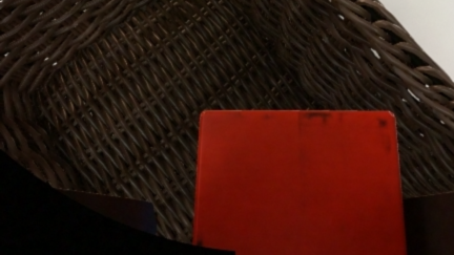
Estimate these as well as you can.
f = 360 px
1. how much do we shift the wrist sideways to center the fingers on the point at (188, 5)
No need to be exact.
Left by 0.05 metres.
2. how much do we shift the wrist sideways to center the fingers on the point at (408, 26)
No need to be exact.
Right by 0.10 metres.
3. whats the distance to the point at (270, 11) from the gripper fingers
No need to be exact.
Approximately 0.12 metres.
